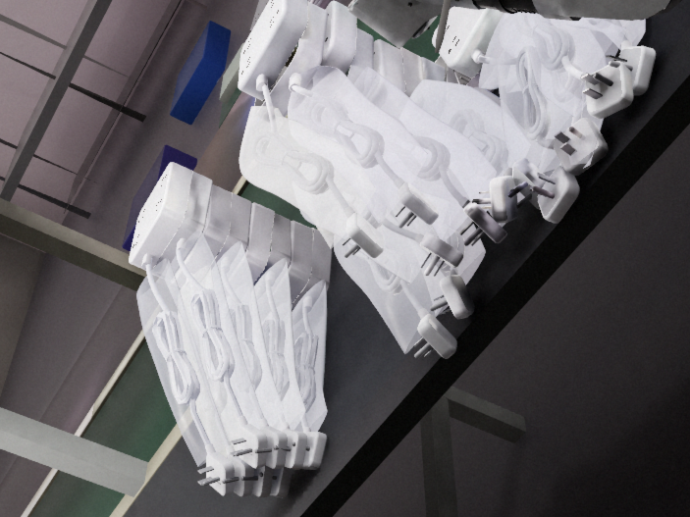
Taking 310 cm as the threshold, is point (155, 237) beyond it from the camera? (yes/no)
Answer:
no
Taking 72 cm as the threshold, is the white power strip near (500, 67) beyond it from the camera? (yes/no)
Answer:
yes
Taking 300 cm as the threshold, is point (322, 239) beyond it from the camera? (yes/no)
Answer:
no
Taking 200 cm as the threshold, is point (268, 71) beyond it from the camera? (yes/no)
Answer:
no
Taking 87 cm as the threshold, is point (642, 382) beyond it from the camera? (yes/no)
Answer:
yes
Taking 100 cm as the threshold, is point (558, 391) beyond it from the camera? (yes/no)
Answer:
yes
